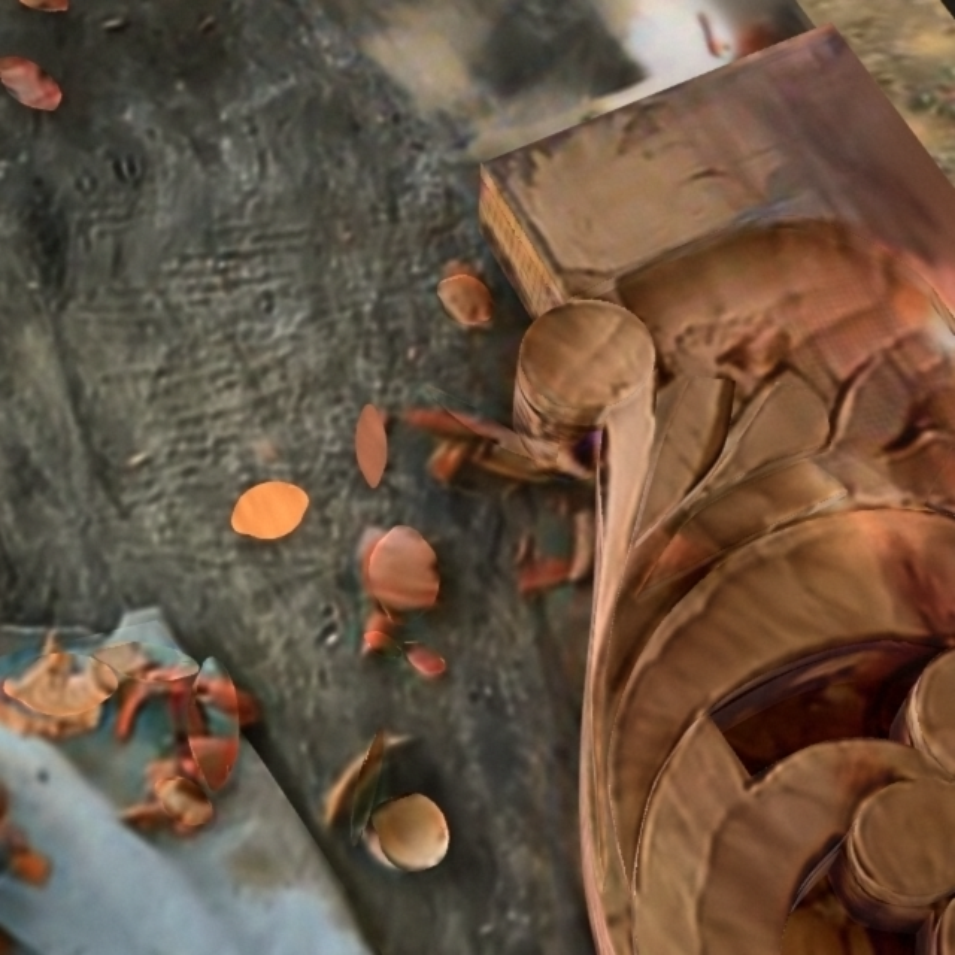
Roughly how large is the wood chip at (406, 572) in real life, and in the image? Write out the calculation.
Physical span ≈ 2.1 cm
Endpoints: (374, 593), (435, 553)
Span in the image = √((435 - 374)² + (593 - 553)²) = 73 px
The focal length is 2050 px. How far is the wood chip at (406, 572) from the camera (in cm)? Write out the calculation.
Depth = focal length × physical span / span in the image = 2050 × 2.1 / 73 = 59.0 cm
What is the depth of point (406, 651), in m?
0.564
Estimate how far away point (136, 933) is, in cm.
52.6
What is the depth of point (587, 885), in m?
0.529
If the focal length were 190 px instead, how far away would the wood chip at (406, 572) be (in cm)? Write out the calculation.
Depth = focal length × physical span / span in the image = 190 × 2.1 / 73 = 5.5 cm
